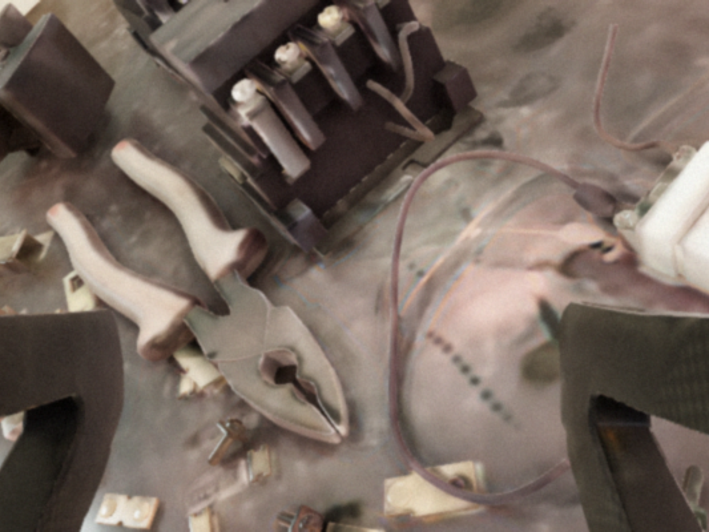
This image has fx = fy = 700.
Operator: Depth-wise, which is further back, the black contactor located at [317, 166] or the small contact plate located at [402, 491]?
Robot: The black contactor
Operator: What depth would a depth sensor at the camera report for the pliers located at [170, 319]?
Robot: 25 cm
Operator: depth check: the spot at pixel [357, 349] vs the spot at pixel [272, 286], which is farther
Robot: The spot at pixel [272, 286]
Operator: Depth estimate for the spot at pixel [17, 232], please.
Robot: 37 cm
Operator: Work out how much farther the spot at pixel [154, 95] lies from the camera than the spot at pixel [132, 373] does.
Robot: 12 cm
